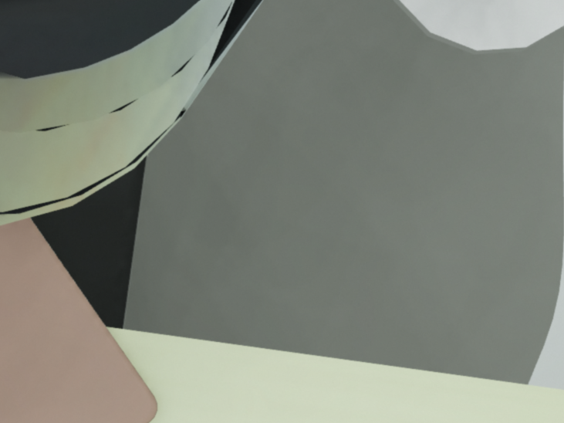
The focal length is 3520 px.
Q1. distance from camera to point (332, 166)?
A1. 186 cm

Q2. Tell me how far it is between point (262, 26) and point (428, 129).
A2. 10 cm

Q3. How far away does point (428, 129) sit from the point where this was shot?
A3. 187 cm

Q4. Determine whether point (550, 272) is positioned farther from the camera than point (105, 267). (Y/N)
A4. Y

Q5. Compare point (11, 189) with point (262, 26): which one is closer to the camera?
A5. Point (11, 189)

